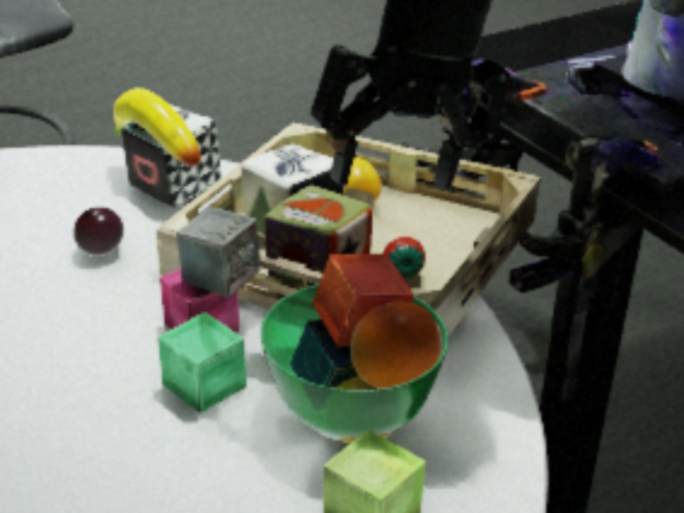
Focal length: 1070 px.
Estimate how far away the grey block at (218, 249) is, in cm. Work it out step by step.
Real size ≈ 8.2 cm
Edges: (218, 208), (218, 294)
Size in pixels = 294 - 208 = 86 px
Depth = focal length · real size / size in pixels = 1070 · 8.2 / 86 = 102.0 cm
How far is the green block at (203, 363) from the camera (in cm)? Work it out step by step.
Real size ≈ 7.5 cm
Edges: (183, 323), (222, 400)
Size in pixels = √((222 - 183)² + (400 - 323)²) = 86 px
Depth = focal length · real size / size in pixels = 1070 · 7.5 / 86 = 93.3 cm
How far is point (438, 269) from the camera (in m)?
1.080
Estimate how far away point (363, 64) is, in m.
0.780
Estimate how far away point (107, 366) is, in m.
0.975
